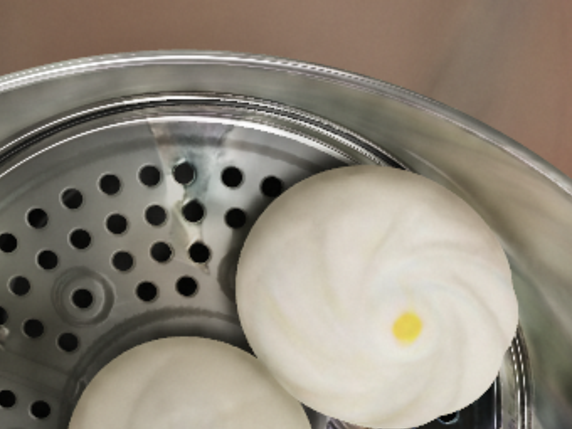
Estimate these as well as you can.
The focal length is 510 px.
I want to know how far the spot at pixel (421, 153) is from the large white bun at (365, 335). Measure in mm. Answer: 51 millimeters
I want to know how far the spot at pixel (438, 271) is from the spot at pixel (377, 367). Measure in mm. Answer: 29 millimeters
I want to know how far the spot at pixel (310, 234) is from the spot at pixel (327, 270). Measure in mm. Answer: 11 millimeters
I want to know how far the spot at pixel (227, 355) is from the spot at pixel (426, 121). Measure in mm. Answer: 86 millimeters
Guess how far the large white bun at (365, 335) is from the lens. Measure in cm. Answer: 13.8 centimeters
